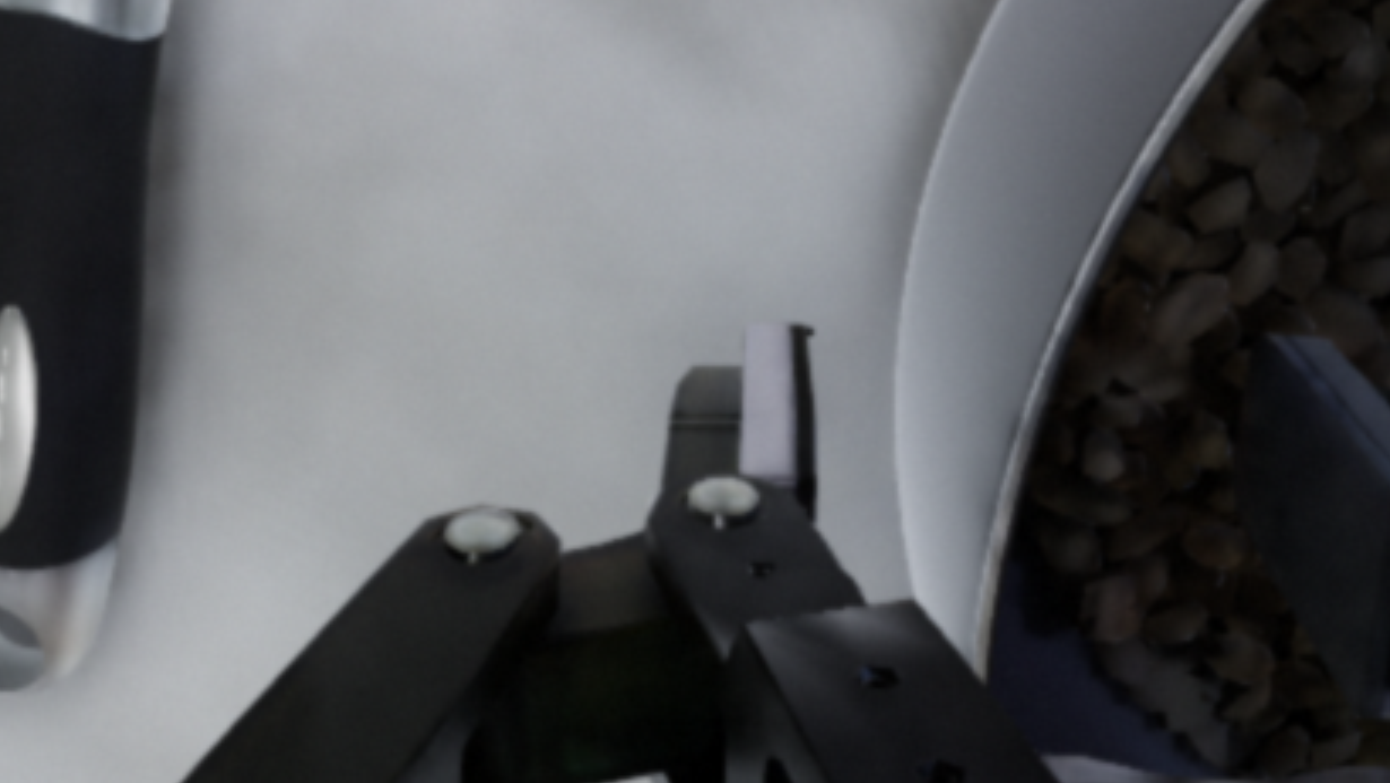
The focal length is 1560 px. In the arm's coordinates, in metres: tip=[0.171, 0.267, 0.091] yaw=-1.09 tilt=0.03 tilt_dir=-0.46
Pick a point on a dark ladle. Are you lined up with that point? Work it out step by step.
Dark ladle: at (83, 171)
Where the gripper would land: (947, 237)
Offset right in the picture ≈ -0.117 m
Offset up in the picture ≈ 0.010 m
Picture right, in the arm's axes = (cos(yaw), sin(yaw)) = (cos(-1.09), sin(-1.09)) = (0.462, -0.887)
Picture up, in the arm's axes = (-sin(yaw), cos(yaw)) = (0.887, 0.462)
Move = offset right × picture right + offset up × picture up = -0.117 × (0.462, -0.887) + 0.010 × (0.887, 0.462) = (-0.045, 0.108) m
Goal = tip + move = (0.171, 0.267) + (-0.045, 0.108) = (0.126, 0.375) m
Distance to move = √((-0.045)² + 0.108²) = 0.117 m
Lined up (within 0.02 m)? 0.117 ≥ 0.02, so no
